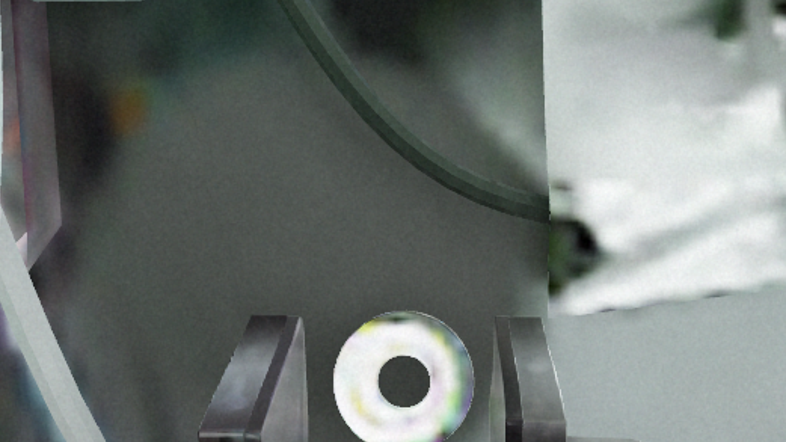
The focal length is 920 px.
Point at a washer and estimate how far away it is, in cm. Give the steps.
Location: (450, 355)
Edges: (333, 382), (473, 382)
Size in the image = 473 - 333 = 140 px
Real size ≈ 2.2 cm
Depth = focal length × real size / size in the image = 920 × 2.2 / 140 = 14.5 cm
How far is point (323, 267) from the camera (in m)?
0.151
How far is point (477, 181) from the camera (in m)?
0.145
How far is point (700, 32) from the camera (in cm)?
14.8
